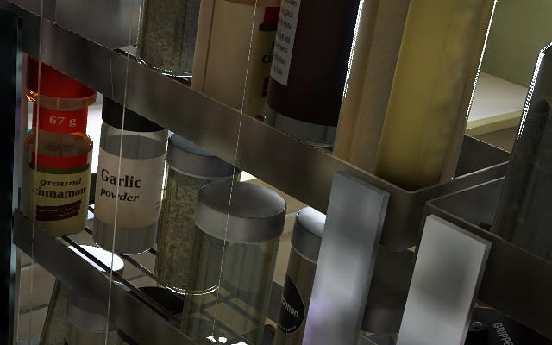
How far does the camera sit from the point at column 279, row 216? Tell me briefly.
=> Roughly 39 cm.
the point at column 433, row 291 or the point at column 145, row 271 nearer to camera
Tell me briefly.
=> Should be the point at column 433, row 291.
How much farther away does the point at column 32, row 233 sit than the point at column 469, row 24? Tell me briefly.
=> Roughly 21 cm.
